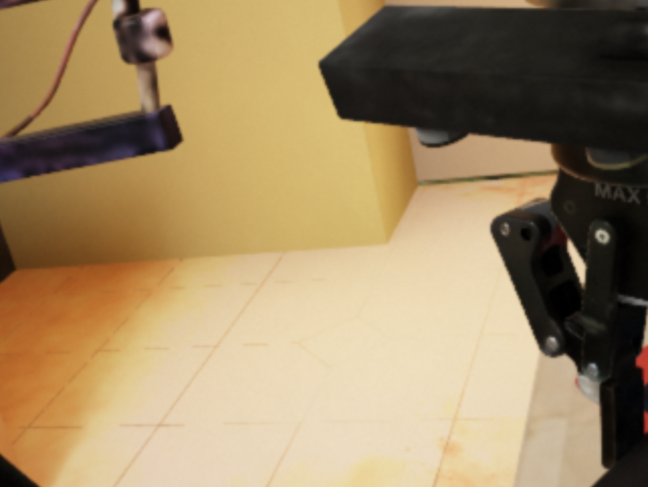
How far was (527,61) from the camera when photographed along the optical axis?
26.8cm

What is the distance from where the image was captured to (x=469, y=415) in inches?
90.71

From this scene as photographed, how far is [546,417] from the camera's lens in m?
0.663

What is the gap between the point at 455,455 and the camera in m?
2.182

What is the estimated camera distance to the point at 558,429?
649mm

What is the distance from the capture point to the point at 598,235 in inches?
14.30

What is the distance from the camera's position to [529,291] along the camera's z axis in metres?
0.401

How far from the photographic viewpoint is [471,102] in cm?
28.2

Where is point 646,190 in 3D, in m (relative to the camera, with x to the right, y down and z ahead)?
(0.110, -0.018, 0.350)

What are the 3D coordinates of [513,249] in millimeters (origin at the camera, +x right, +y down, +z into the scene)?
(73, 2, 400)

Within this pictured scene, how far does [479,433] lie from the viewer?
223.4 centimetres

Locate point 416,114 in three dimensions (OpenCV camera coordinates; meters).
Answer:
(0.027, -0.037, 0.301)
